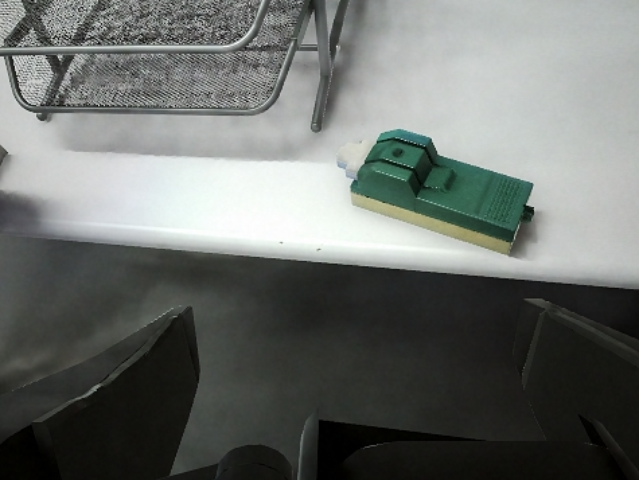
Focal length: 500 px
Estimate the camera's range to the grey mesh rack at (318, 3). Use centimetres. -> 40.0
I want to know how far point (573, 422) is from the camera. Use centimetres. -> 10.0
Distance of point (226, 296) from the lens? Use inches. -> 48.2
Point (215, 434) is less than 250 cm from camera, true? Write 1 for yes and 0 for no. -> 1
